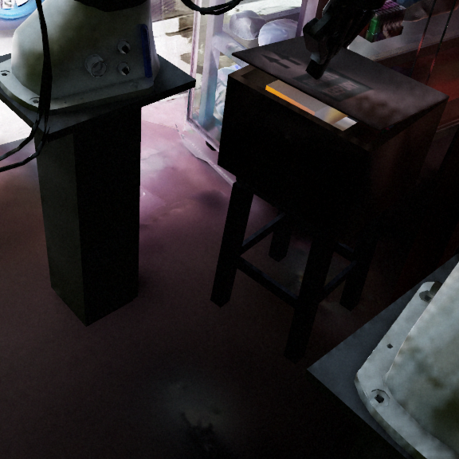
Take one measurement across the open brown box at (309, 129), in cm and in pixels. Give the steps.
Actual size ≈ 32.1 cm
Opposite edges: (226, 91), (417, 179)
Size in pixels = √((417 - 226)² + (179 - 91)²) = 210 px
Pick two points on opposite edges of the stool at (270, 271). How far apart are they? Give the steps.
Actual size ≈ 27.5 cm
Opposite edges: (217, 260), (362, 290)
Size in pixels = √((362 - 217)² + (290 - 260)²) = 148 px
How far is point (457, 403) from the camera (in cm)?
48.3
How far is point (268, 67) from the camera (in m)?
0.876
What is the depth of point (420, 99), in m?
0.884
